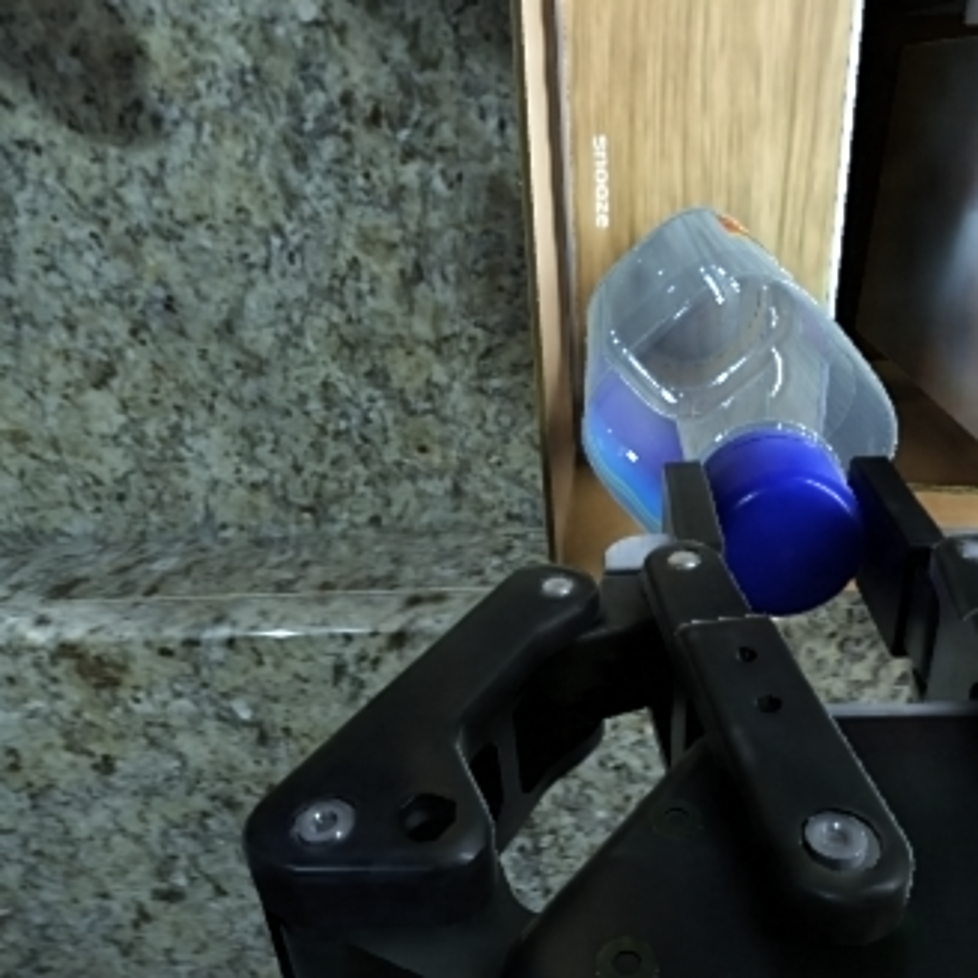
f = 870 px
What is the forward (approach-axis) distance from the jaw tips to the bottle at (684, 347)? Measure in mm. 28 millimeters.
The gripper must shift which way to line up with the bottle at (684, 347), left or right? Left.
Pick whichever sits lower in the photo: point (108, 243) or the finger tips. The finger tips.
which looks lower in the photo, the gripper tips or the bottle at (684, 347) The gripper tips.
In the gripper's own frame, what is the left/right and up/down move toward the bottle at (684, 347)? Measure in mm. 15 millimeters to the left, 23 millimeters up.
